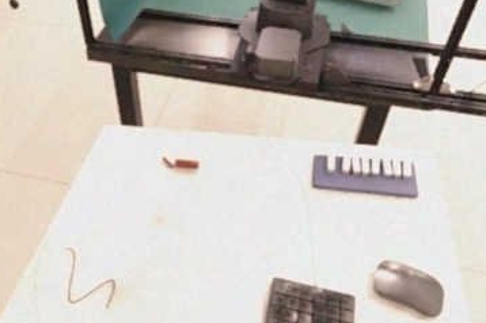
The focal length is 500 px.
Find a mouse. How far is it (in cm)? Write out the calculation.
Location: (398, 285)
Opposite edges: (402, 305), (418, 268)
Span in the image = √((418 − 402)² + (305 − 268)²) = 40 px
Actual span ≈ 5.9 cm
Distance from the camera = focal length × actual span ÷ span in the image = 500 × 5.9 ÷ 40 = 73.8 cm
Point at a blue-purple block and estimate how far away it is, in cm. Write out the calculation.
Location: (376, 183)
Opposite edges: (312, 171), (416, 180)
Span in the image = √((416 − 312)² + (180 − 171)²) = 104 px
Actual span ≈ 17.9 cm
Distance from the camera = focal length × actual span ÷ span in the image = 500 × 17.9 ÷ 104 = 86.1 cm
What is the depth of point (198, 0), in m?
1.319
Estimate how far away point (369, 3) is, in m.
1.278
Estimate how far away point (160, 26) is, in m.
1.240
